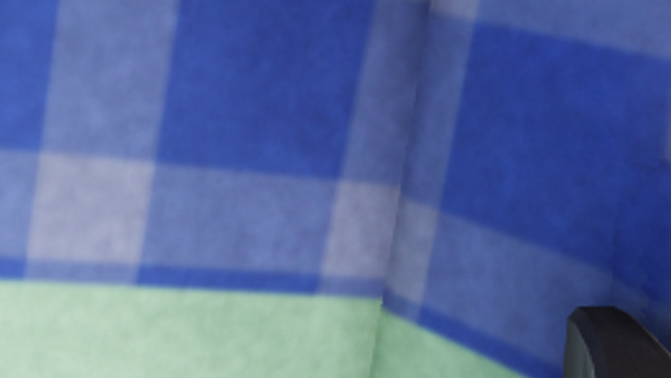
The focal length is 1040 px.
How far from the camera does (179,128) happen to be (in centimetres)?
13.3

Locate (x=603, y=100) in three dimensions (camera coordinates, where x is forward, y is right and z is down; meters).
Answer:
(0.118, 0.030, -0.010)

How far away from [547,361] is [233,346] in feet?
0.144

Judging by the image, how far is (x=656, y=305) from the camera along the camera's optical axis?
0.350 ft

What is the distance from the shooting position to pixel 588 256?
4.72 inches

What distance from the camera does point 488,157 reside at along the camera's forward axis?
0.432ft

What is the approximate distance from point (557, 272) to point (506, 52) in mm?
28

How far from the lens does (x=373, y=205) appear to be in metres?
0.145

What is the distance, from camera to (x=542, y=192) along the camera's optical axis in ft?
0.410

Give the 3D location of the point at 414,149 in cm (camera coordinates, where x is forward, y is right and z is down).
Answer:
(14.2, 1.1, -0.5)

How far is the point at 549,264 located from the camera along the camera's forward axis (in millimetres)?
126

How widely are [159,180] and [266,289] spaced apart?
0.073 feet

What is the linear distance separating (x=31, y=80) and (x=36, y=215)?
0.057ft

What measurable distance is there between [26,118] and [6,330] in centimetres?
2.8

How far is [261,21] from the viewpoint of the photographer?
0.132m

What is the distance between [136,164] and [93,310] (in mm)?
20

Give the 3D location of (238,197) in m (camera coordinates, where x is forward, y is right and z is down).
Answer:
(0.139, -0.013, 0.001)

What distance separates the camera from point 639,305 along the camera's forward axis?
11.0 centimetres
